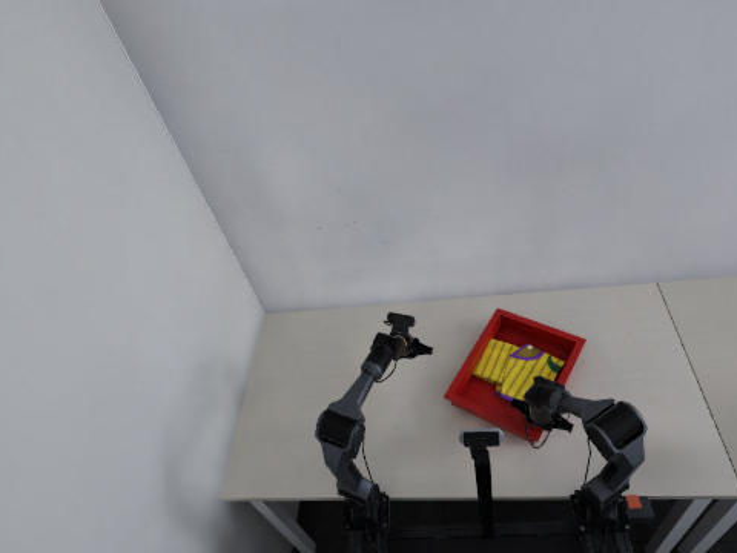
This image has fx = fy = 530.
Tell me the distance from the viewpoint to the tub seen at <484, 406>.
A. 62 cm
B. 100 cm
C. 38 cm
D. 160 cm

D.

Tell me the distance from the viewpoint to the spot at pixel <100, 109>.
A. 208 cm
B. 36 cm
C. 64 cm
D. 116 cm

D.

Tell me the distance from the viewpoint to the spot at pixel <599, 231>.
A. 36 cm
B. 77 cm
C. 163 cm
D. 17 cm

C.

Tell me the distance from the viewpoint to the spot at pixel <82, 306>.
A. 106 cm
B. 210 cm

A.

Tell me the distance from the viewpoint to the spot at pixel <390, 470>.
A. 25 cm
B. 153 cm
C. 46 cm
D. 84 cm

B.

